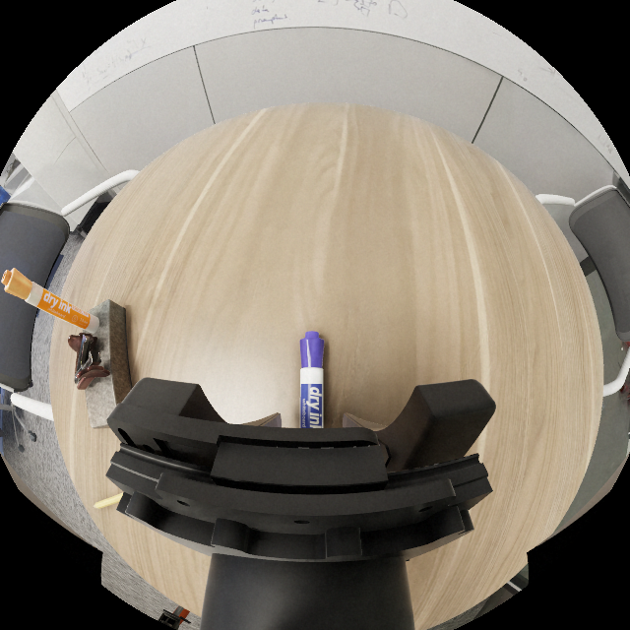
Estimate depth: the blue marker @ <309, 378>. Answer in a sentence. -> The blue marker @ <309, 378> appears at a camera distance of 16.9 cm.
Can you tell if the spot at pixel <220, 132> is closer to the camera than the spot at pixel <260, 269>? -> no
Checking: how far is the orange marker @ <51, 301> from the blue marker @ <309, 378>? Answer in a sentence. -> The actual distance between the orange marker @ <51, 301> and the blue marker @ <309, 378> is close to 23.1 cm.
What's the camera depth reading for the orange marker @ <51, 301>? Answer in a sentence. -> By my estimate, the orange marker @ <51, 301> is 10.9 cm from the camera.
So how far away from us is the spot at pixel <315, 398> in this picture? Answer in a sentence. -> The z-distance from the camera to the spot at pixel <315, 398> is 16.5 cm.
